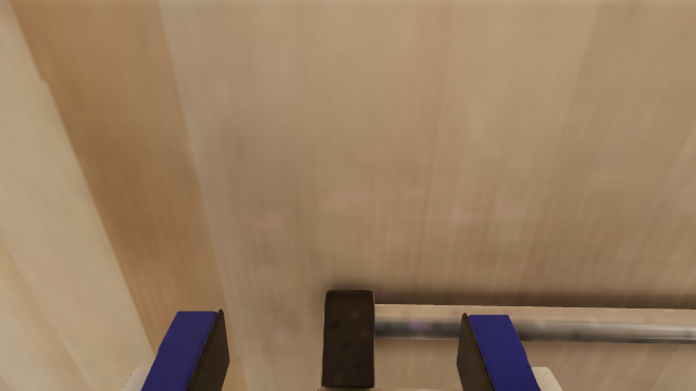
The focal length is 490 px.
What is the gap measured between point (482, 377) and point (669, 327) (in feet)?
0.30

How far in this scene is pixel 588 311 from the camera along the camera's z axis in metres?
0.17

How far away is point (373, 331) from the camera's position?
0.525ft

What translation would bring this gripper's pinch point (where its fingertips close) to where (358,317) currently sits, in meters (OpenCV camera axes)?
(0.005, 0.001, 0.027)

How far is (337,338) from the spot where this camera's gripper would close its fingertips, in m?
0.03

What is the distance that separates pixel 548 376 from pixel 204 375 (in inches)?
3.07

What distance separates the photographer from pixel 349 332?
6.27 inches

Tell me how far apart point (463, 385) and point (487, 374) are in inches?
0.82

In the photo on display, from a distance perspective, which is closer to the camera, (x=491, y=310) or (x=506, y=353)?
(x=506, y=353)

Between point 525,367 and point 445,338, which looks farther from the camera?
point 445,338

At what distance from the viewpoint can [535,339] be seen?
0.16 meters

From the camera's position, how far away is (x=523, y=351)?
115 millimetres

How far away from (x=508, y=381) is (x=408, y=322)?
58 millimetres

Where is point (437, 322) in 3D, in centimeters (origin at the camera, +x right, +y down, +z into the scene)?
(3.0, 4.2, 16.3)

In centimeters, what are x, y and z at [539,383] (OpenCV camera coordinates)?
(4.2, 4.2, 10.9)

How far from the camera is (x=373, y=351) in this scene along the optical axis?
157mm

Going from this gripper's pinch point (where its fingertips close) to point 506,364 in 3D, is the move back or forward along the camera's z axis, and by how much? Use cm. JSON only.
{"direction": "back", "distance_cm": 2.3}

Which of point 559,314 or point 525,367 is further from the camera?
point 559,314

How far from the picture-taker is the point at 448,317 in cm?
16.4

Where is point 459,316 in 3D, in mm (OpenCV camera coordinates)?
(37, 40, 164)

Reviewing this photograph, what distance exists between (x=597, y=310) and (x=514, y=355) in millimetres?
69

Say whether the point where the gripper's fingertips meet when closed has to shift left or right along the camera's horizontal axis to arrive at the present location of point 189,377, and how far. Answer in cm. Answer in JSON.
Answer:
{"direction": "left", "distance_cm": 3.3}

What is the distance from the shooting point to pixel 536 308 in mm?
166

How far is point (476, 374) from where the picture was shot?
115mm
